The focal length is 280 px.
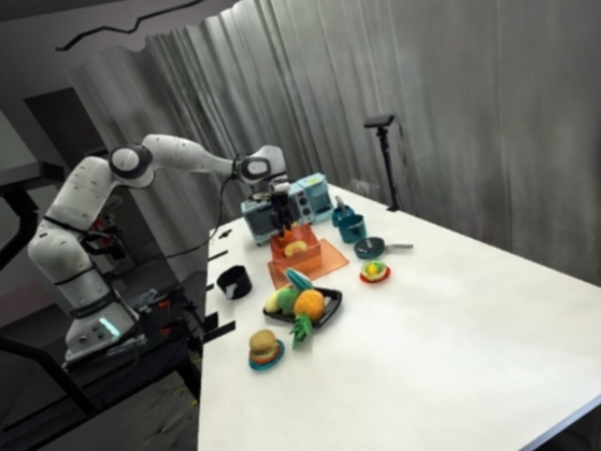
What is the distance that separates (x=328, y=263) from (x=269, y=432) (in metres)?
0.604

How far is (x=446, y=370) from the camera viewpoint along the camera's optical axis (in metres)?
0.535

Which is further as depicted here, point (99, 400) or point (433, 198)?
point (433, 198)

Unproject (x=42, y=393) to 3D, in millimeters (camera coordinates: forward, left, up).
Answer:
(882, 778, -512)

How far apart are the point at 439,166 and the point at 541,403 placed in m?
0.815

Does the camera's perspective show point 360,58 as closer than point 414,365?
No

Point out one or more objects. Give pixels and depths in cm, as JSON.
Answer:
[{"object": "orange cloth napkin", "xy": [332, 256], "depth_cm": 109.9}, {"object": "orange pineapple plush", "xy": [310, 310], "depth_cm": 75.0}, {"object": "teal pot", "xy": [355, 234], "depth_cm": 111.7}]

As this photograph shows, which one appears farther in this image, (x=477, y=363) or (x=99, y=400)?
(x=99, y=400)

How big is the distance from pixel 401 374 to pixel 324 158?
7.202 ft

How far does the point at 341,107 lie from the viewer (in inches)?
80.74

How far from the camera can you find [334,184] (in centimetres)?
261.4

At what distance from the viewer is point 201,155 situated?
3.398 feet

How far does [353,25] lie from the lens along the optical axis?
1.429m

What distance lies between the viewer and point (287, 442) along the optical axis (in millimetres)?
519

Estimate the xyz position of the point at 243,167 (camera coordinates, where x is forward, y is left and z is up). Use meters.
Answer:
(1.062, 0.204, 0.208)

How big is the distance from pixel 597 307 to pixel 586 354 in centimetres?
13.6

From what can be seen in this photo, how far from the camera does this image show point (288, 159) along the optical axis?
2.993 m

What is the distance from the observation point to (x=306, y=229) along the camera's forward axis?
4.090ft
